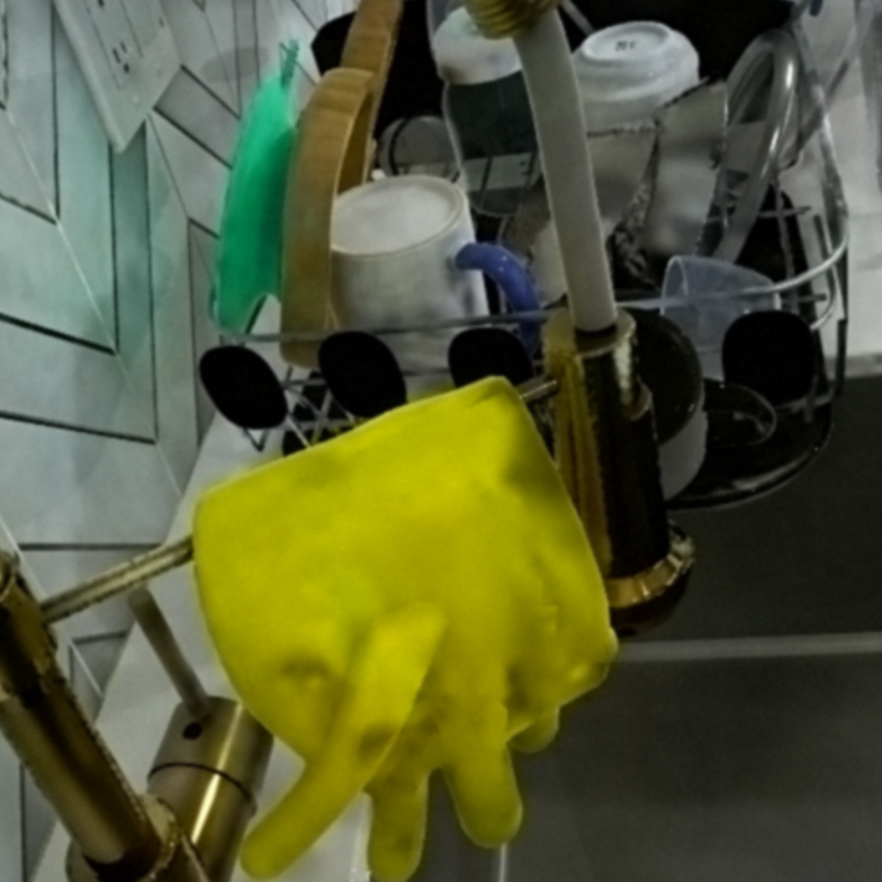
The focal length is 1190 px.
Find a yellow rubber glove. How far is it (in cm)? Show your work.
Location: (474, 537)
Edge pixels: (241, 699), (600, 577)
Size in the image = √((600 − 241)² + (699 − 577)²) = 379 px
Real size ≈ 11.8 cm
Distance = focal length × real size ÷ size in the image = 1190 × 11.8 ÷ 379 = 37.1 cm
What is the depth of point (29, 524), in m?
0.55
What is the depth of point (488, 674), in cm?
37.4
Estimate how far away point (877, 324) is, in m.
0.68
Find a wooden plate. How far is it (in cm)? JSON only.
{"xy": [328, 141], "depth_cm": 55.8}
